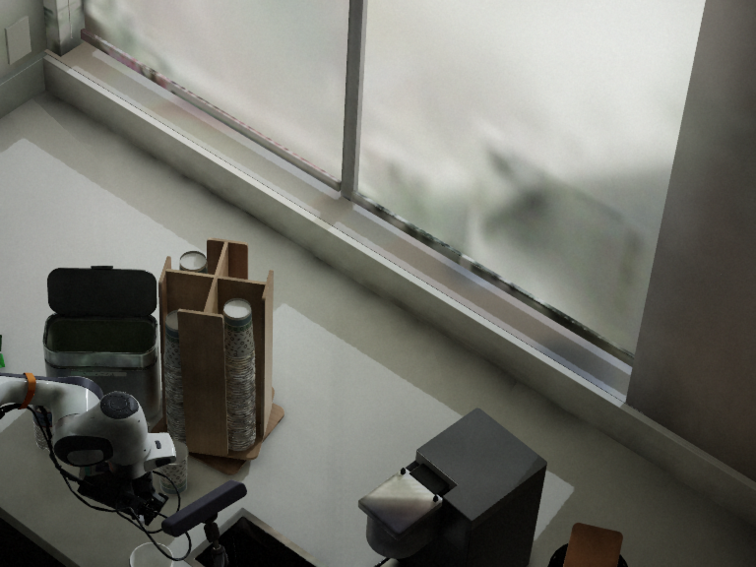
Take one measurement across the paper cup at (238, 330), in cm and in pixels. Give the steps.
Actual span ~ 12.9 cm
Endpoints: (237, 298), (240, 358)
Apparent span = sqrt((240 - 237)**2 + (358 - 298)**2) = 60 px
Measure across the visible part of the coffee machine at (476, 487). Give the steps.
Actual span ~ 34.1 cm
Endpoints: (377, 487), (543, 487)
Apparent span = 543 - 377 = 166 px
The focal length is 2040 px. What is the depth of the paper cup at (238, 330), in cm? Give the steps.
Distance = focal length * actual span / apparent span = 2040 * 12.9 / 60 = 438.6 cm
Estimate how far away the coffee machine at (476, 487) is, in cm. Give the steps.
Distance = focal length * actual span / apparent span = 2040 * 34.1 / 166 = 419.1 cm
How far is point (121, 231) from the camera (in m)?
4.97
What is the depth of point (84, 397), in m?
3.90
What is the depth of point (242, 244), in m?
4.29
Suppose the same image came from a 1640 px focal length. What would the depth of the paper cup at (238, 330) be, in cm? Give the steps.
Distance = focal length * actual span / apparent span = 1640 * 12.9 / 60 = 352.6 cm
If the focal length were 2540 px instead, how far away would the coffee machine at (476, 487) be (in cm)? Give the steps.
Distance = focal length * actual span / apparent span = 2540 * 34.1 / 166 = 521.8 cm
